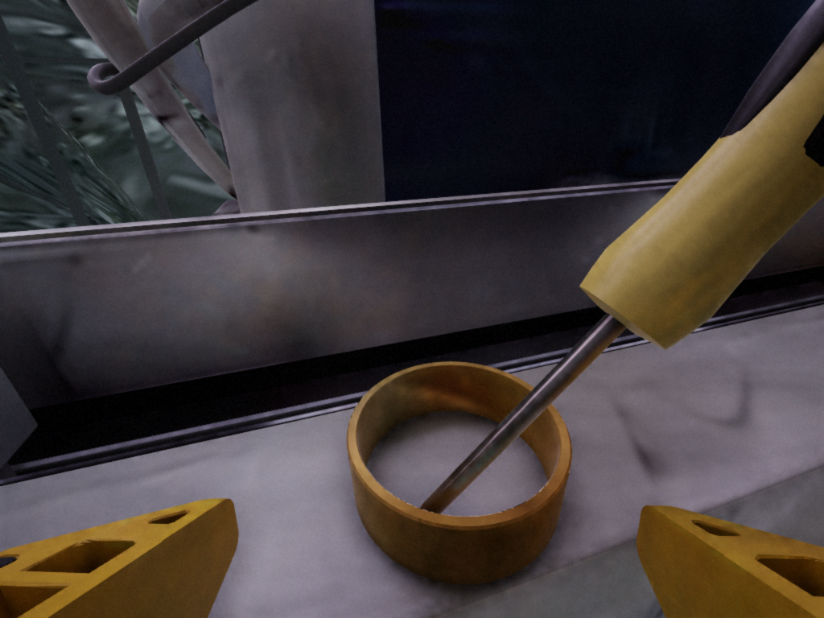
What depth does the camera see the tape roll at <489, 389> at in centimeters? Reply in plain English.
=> Around 14.1 cm.
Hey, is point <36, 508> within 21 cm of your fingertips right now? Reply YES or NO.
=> YES
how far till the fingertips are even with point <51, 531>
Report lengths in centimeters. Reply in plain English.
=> 1.5 cm from the fingertips.
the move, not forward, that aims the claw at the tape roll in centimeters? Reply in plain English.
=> 2.4 cm right and 0.3 cm up in the gripper frame.
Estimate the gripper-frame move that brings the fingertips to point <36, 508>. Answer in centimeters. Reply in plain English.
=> Measured from the fingertips in the gripper frame, point <36, 508> lies 12.8 cm left, 2.4 cm down and 2.2 cm forward.
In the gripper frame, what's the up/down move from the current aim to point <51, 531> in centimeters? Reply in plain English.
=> It's 2.5 cm down.
